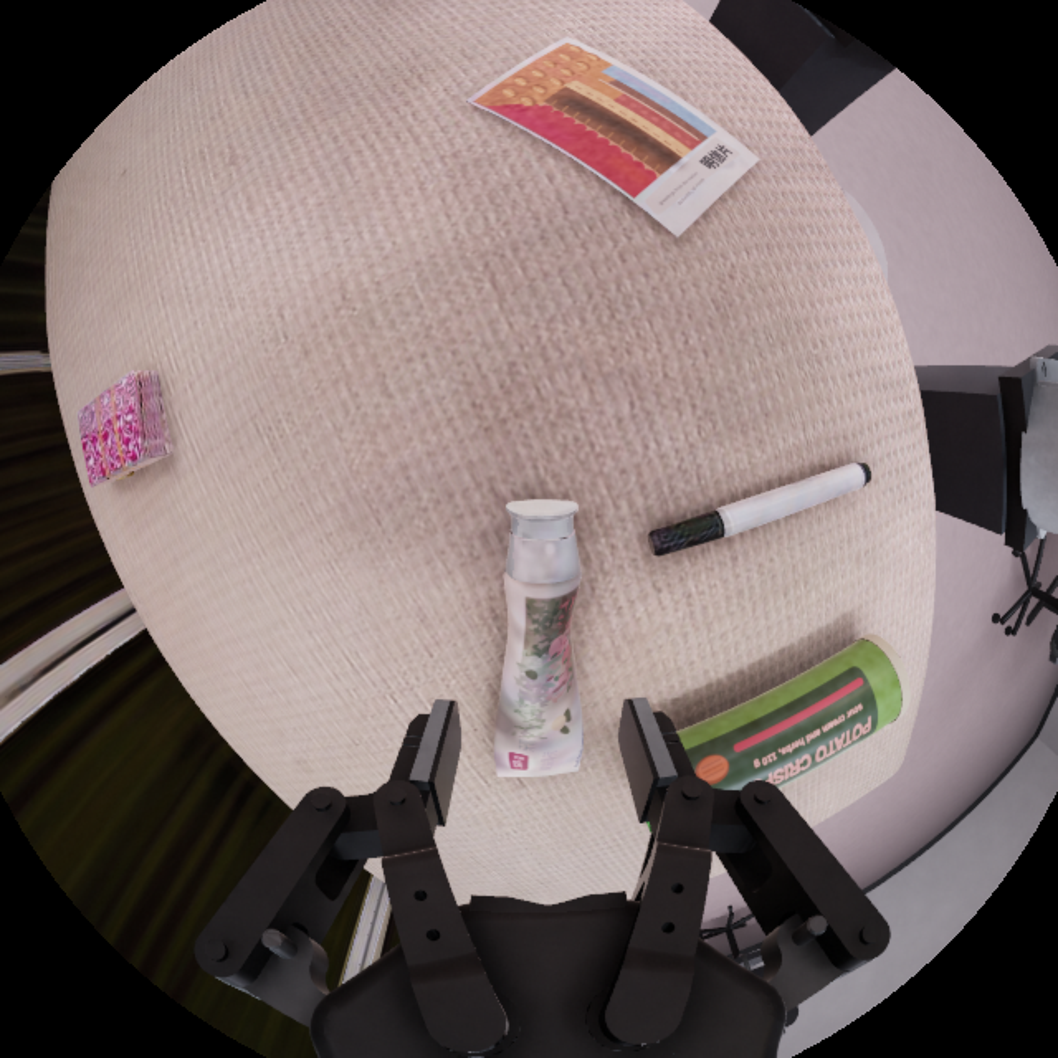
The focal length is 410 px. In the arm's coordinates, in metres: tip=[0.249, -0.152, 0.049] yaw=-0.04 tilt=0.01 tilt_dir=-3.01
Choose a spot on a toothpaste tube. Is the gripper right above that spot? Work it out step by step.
Toothpaste tube: at (551, 728)
Going straight down, the gripper lands at: (538, 646)
Gap right in the image ≈ 0.007 m
Gap up in the image ≈ -0.059 m
Image right, in the arm's axes = (cos(yaw), sin(yaw)) = (cos(-0.04), sin(-0.04)) = (0.999, -0.040)
Image up, in the arm's axes = (-sin(yaw), cos(yaw)) = (0.040, 0.999)
Move = gap right × image right + gap up × image up = 0.007 × (0.999, -0.040) + (-0.059) × (0.040, 0.999) = (0.005, -0.059) m
Target = tip + move = (0.249, -0.152) + (0.005, -0.059) = (0.254, -0.211) m
Length of the move = √(0.005² + (-0.059)²) = 0.059 m
Lined up (within 0.02 m)? 0.059 ≥ 0.02, so no
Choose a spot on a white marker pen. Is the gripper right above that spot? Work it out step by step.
White marker pen: at (759, 514)
Going straight down, the gripper lands at: (538, 646)
Gap right in the image ≈ 0.111 m
Gap up in the image ≈ 0.053 m
Image right, in the arm's axes = (cos(yaw), sin(yaw)) = (cos(-0.04), sin(-0.04)) = (0.999, -0.040)
Image up, in the arm's axes = (-sin(yaw), cos(yaw)) = (0.040, 0.999)
Move = gap right × image right + gap up × image up = 0.111 × (0.999, -0.040) + 0.053 × (0.040, 0.999) = (0.113, 0.049) m
Target = tip + move = (0.249, -0.152) + (0.113, 0.049) = (0.362, -0.103) m
Length of the move = √(0.113² + 0.049²) = 0.123 m
Lined up (within 0.02 m)? 0.123 ≥ 0.02, so no
